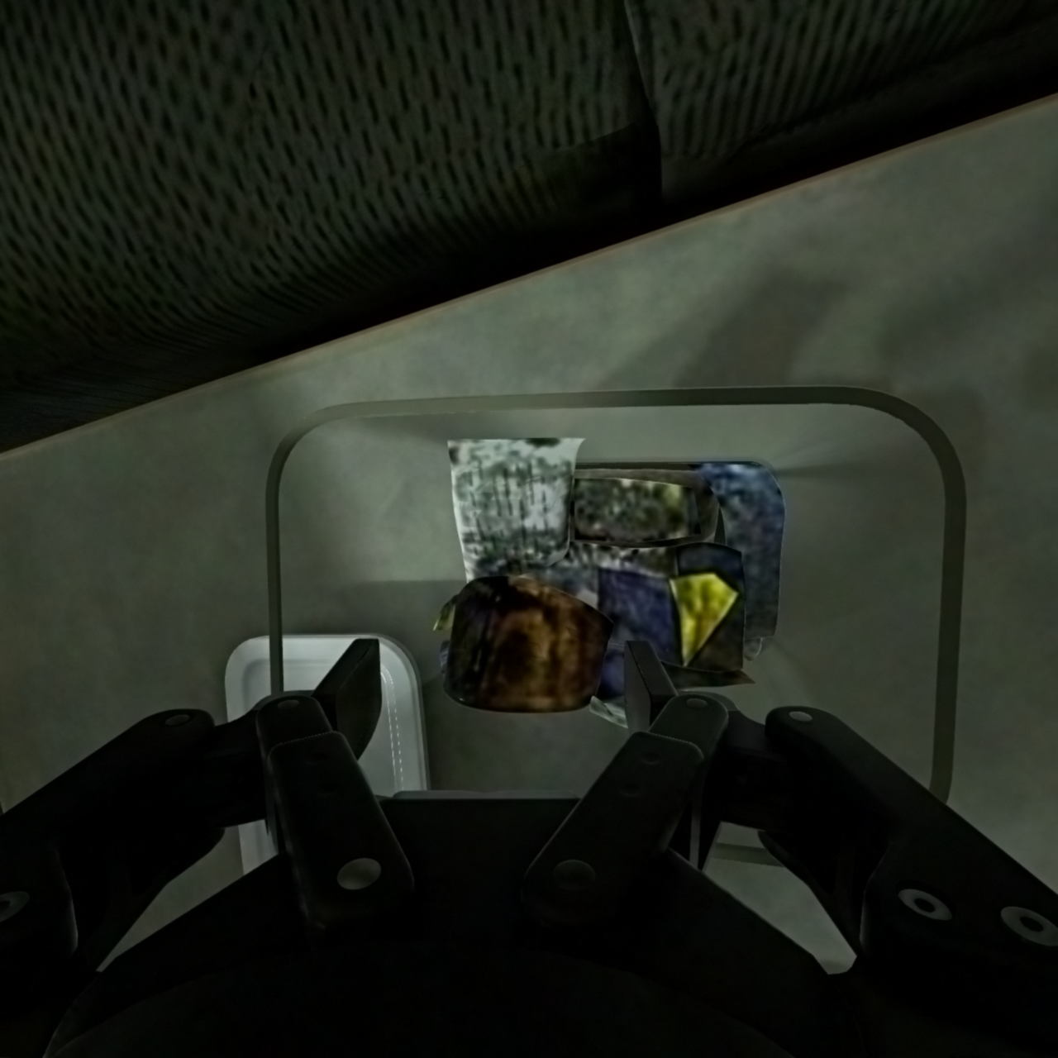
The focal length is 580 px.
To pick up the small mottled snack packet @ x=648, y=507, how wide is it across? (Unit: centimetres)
2.3 centimetres
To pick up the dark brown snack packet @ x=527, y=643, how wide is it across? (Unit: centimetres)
5.6 centimetres
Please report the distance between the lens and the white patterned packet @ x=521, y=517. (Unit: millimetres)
213 millimetres
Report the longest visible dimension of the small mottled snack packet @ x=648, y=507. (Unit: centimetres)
4.6 centimetres
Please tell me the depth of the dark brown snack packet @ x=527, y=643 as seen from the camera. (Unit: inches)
7.9 inches
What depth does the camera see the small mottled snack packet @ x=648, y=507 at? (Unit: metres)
0.218 metres
